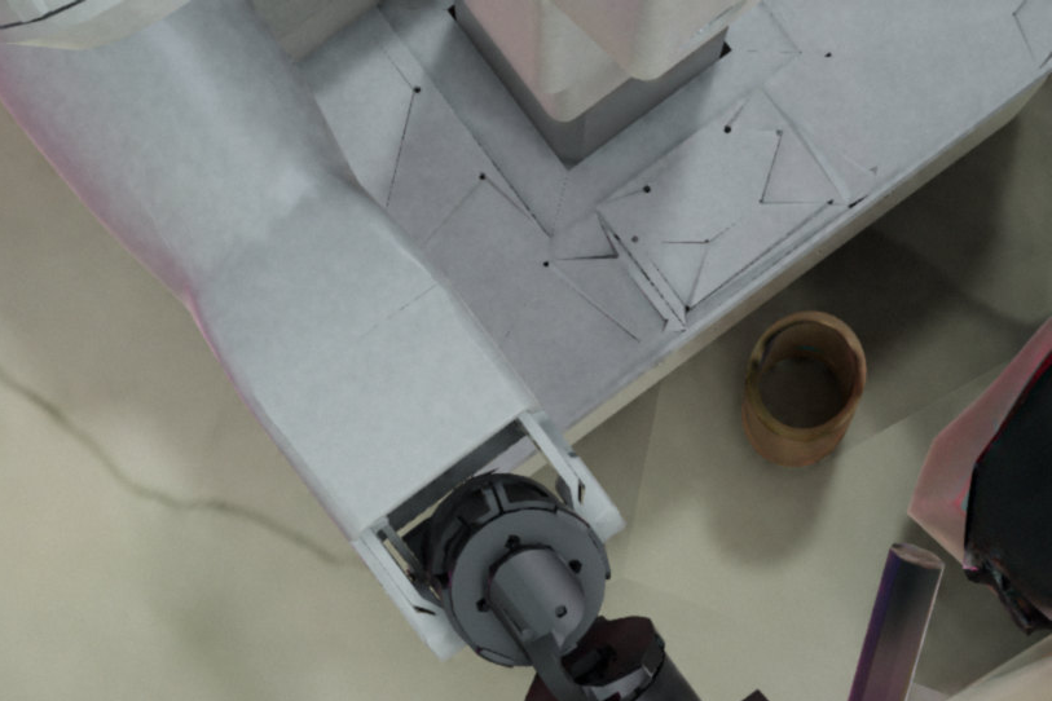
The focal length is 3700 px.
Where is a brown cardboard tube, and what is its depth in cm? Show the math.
Pixel: (775, 439)
Edge pixels: (748, 370), (857, 407)
Size in the image = √((857 − 748)² + (407 − 370)²) = 115 px
Physical size ≈ 7.2 cm
Depth = focal length × physical size ÷ size in the image = 3700 × 7.2 ÷ 115 = 231.7 cm
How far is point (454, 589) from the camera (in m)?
1.424
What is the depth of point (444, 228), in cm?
222.1
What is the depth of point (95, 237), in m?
2.473
